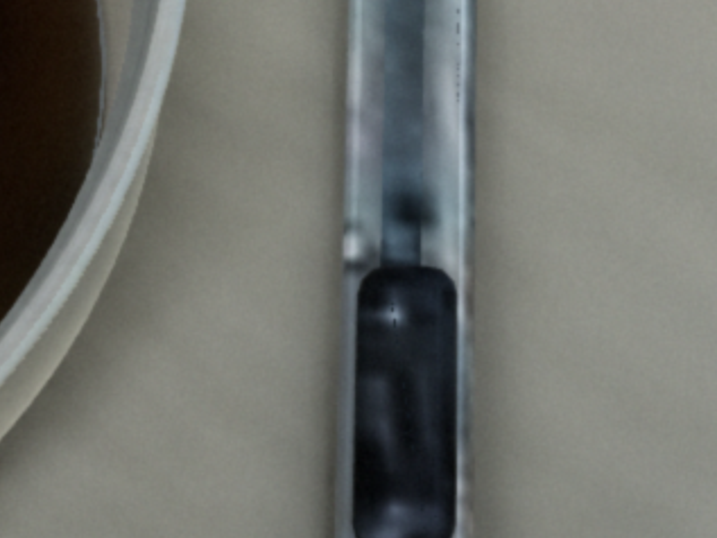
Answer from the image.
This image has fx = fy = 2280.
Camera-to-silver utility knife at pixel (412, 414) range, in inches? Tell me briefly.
Around 8.4 in.

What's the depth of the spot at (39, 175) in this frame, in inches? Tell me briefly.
Depth: 8.2 in.

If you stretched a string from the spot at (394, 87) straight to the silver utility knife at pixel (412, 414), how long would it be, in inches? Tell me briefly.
The distance is about 1.4 in.

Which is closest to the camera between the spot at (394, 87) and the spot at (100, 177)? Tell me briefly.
The spot at (100, 177) is the nearer one.

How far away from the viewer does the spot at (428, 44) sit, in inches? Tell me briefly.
Estimated at 9.0 in.

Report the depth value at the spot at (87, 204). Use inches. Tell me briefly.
Maybe 6.6 in.

